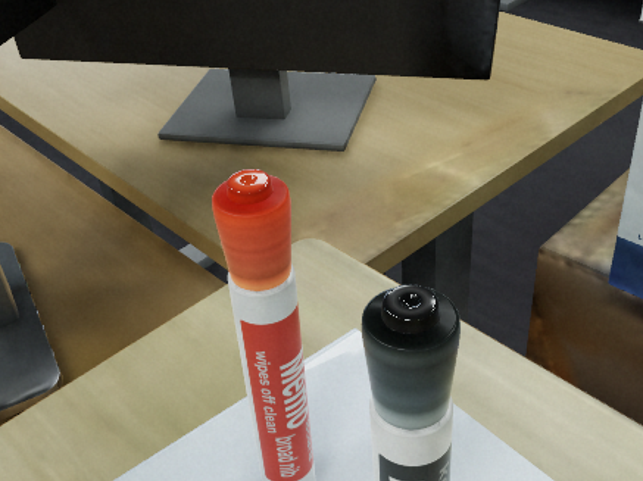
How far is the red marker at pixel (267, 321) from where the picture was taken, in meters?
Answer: 0.200 m
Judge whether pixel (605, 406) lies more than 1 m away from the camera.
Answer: No
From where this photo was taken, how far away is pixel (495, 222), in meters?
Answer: 1.985 m
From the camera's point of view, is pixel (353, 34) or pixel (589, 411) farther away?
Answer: Pixel (353, 34)
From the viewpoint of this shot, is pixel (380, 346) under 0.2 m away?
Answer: Yes
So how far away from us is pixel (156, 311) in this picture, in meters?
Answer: 0.712 m
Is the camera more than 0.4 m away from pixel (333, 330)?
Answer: Yes
